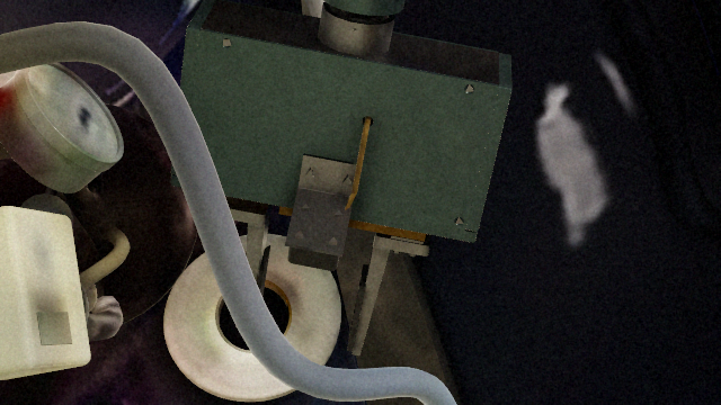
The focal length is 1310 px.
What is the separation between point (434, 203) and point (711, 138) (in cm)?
17.3

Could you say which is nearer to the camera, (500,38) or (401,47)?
(401,47)

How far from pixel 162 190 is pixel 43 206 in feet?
0.346

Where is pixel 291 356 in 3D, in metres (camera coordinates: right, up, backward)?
(-0.019, -0.042, -0.354)

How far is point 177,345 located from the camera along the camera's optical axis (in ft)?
2.311

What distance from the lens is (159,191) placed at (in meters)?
0.726

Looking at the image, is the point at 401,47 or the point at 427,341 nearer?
the point at 401,47

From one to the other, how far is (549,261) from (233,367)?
0.178m

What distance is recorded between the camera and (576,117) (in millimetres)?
719

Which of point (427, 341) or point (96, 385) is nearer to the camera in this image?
point (96, 385)

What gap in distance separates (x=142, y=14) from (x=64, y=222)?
24.4cm

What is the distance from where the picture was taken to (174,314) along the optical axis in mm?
708

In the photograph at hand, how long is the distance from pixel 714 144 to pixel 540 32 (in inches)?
4.51

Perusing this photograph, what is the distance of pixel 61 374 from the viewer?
71.3 centimetres

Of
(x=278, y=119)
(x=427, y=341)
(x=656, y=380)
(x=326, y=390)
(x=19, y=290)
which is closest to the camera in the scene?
(x=326, y=390)

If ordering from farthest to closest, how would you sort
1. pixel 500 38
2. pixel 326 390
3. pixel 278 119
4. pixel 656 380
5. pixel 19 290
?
pixel 500 38 → pixel 656 380 → pixel 278 119 → pixel 19 290 → pixel 326 390

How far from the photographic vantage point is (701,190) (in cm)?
69.5

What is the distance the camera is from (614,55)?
730 mm

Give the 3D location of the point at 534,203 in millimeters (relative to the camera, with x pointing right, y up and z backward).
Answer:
(94, 0, -706)

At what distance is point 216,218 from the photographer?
0.319 meters

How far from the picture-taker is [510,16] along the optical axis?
2.403 ft

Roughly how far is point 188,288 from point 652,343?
25.0 centimetres

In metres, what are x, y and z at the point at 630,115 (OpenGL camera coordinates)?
(0.149, 0.048, -0.721)
